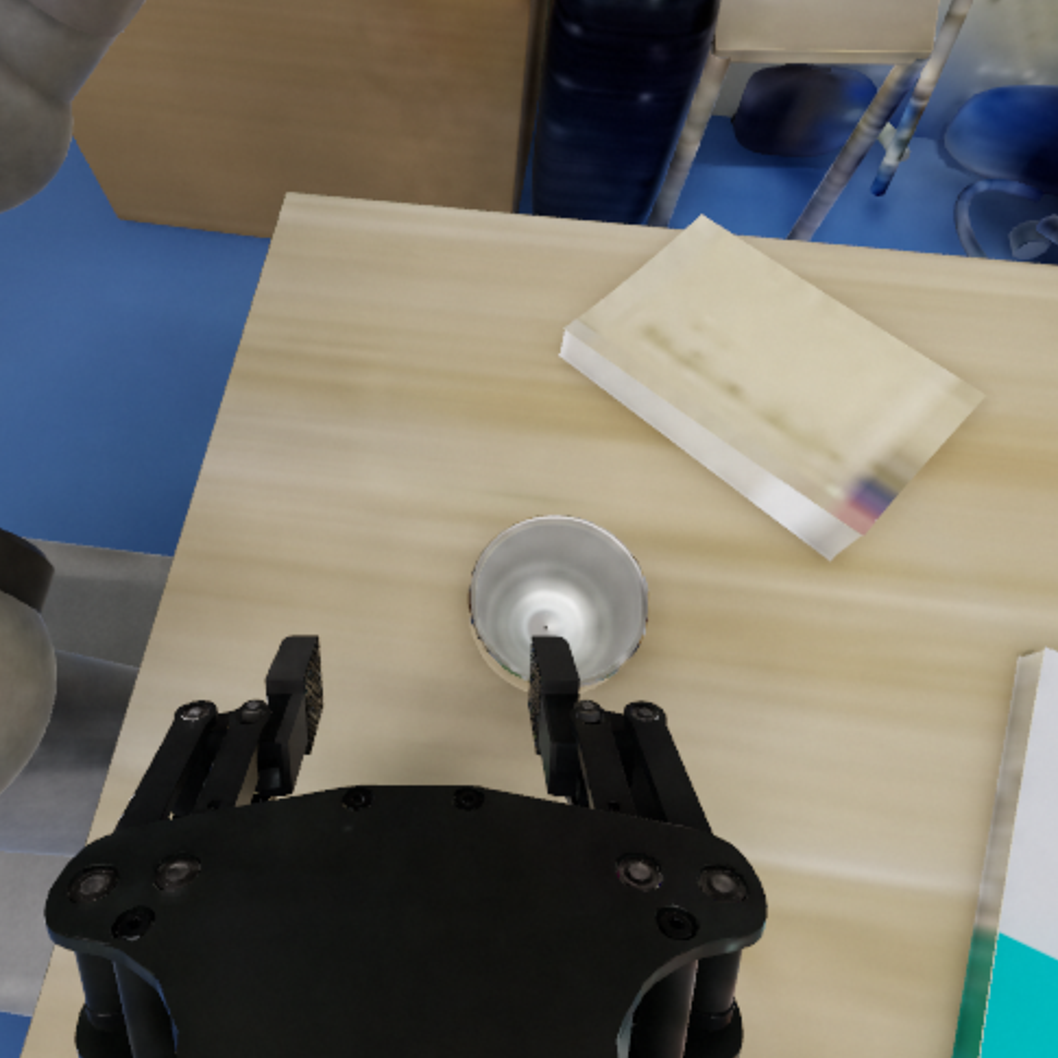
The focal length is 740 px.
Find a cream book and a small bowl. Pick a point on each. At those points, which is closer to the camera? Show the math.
Cream book: pixel (659, 350), depth ≈ 41.4 cm
Small bowl: pixel (539, 579), depth ≈ 37.3 cm
Depths: 37.3 < 41.4
Answer: small bowl
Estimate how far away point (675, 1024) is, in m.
0.090
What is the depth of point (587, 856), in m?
0.098
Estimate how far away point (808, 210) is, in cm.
129.2
